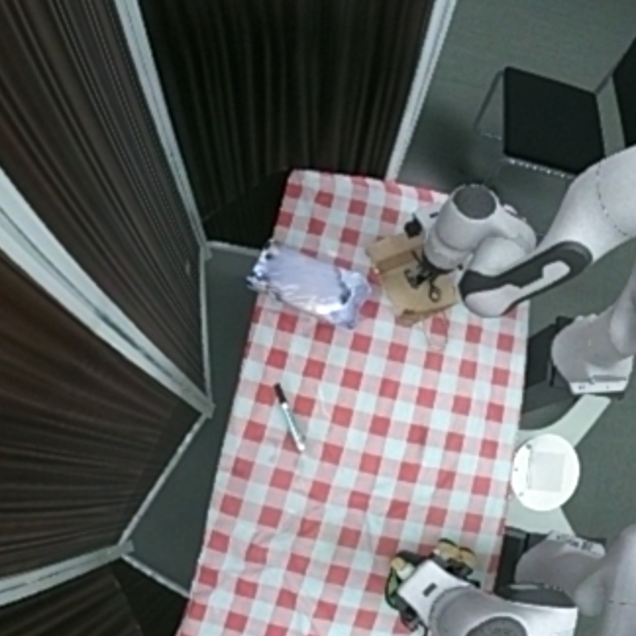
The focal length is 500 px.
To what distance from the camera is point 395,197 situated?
1185 mm

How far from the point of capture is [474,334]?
3.577ft

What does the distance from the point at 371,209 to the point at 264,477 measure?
2.161ft

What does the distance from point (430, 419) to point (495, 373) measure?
0.18m

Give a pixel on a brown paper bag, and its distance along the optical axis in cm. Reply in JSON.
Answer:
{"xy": [383, 256], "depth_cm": 112.0}

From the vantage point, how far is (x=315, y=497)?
38.36 inches

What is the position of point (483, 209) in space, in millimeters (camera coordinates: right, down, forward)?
(260, -164, 739)

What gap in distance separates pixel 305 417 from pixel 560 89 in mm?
1587

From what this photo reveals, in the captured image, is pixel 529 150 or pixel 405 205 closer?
pixel 405 205

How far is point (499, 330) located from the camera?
1.09 metres

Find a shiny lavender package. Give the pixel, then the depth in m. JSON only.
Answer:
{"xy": [322, 285], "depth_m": 1.052}

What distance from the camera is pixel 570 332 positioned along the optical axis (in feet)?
3.39

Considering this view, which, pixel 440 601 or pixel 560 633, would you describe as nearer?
pixel 560 633

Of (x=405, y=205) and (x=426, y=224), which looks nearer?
(x=426, y=224)

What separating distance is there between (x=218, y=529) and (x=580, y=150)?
165.0 cm

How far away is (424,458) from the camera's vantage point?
1.01 m

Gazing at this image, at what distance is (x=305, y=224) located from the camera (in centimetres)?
115.2

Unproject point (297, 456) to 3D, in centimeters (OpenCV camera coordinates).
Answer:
(-4.1, 28.3, 99.8)

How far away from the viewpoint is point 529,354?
47.57 inches
